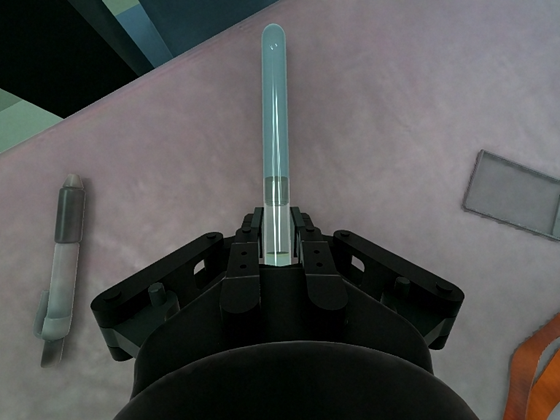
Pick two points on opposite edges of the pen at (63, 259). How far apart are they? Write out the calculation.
True span ≈ 14.4 cm
Opposite edges: (43, 368), (80, 177)
Apparent span = √((80 − 43)² + (368 − 177)²) = 195 px
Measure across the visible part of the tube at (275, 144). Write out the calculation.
True span ≈ 1.8 cm
Opposite edges: (263, 145), (287, 144)
Apparent span = √((287 − 263)² + (145 − 144)²) = 24 px
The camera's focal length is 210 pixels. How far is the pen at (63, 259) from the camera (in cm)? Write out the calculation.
Distance = focal length × true span ÷ apparent span = 210 × 14.4 ÷ 195 = 15.5 cm
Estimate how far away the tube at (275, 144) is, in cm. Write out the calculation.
Distance = focal length × true span ÷ apparent span = 210 × 1.8 ÷ 24 = 15.8 cm
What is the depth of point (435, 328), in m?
0.071
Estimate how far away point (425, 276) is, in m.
0.083
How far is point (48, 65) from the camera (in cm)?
26.0
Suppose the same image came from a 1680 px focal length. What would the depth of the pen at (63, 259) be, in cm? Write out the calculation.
Distance = focal length × true span ÷ apparent span = 1680 × 14.4 ÷ 195 = 124.1 cm
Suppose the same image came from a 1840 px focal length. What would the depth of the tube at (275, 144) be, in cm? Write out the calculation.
Distance = focal length × true span ÷ apparent span = 1840 × 1.8 ÷ 24 = 138.0 cm
